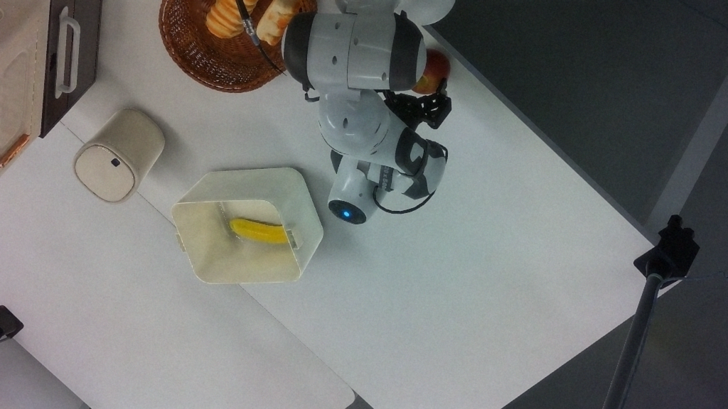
| sensor-to-cream open plastic box @ (258, 204) distance (m) | 4.63 |
| distance from camera to the lidded canister @ (123, 142) (m) | 4.53 |
| closest to lens, the surface at (434, 146) or the yellow banana @ (242, 226) | surface at (434, 146) |
| camera proximity the surface at (47, 224) vs the surface at (645, 304) | surface at (645, 304) |
| the surface at (540, 160) camera distance (m) | 4.29 |
| depth reading for the surface at (422, 32) (m) | 4.23 |
| measured depth of the surface at (667, 92) (m) | 5.03 |
